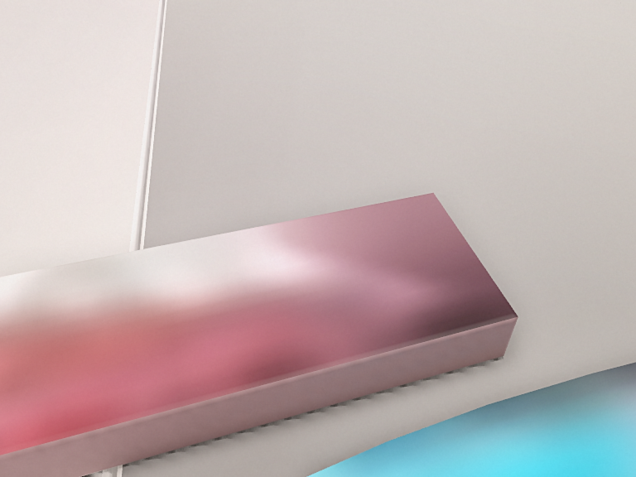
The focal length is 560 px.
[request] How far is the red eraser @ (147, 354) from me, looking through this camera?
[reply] ~10.3 centimeters.
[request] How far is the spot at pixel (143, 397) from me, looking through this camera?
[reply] ~9.7 centimeters.
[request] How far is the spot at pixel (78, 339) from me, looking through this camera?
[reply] ~10.6 centimeters.
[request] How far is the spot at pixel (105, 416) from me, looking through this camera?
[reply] ~9.5 centimeters.
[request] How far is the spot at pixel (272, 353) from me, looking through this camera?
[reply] ~10.3 centimeters.
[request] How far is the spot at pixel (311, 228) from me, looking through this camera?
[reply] ~12.7 centimeters.
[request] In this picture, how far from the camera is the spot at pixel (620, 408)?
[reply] ~10.2 centimeters.
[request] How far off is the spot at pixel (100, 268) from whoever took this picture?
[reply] ~11.9 centimeters.
